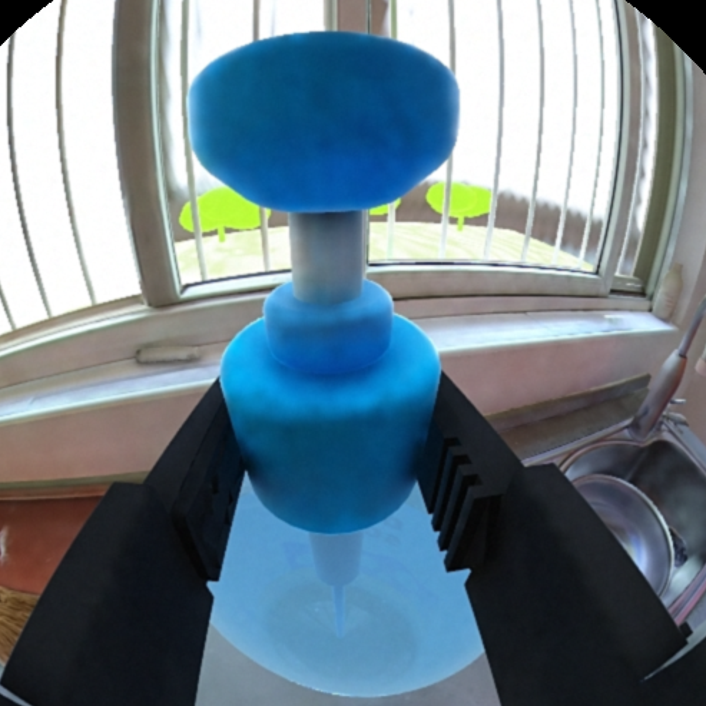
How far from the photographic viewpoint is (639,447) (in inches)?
20.75

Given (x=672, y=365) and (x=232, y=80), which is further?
(x=672, y=365)

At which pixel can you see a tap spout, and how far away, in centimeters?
(703, 308), 36.8 centimeters

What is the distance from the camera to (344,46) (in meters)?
0.019

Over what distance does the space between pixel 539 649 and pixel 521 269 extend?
2.184 ft

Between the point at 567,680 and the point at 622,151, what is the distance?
0.900m

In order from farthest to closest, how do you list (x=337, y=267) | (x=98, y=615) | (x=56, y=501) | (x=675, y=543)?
(x=675, y=543) > (x=56, y=501) > (x=337, y=267) > (x=98, y=615)

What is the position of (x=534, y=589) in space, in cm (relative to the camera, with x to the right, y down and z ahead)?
(1.9, 2.3, 2.4)

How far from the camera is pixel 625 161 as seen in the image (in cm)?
48.7

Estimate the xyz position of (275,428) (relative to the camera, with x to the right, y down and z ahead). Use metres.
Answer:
(-0.009, 0.009, 0.039)

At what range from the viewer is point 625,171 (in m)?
0.498

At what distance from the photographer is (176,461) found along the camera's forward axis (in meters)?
0.039

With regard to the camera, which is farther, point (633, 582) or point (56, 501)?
point (56, 501)

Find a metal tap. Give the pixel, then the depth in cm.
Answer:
(646, 421), 51.7 cm

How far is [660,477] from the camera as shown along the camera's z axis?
554 mm

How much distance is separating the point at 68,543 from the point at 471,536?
0.583 meters

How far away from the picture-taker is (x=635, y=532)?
0.484m

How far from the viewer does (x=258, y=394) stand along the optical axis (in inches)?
1.58

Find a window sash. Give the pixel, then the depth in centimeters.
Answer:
(479,279), 55.6 centimeters

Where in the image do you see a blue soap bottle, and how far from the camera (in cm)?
(298,573), 4.8 cm

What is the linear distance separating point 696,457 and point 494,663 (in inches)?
37.64
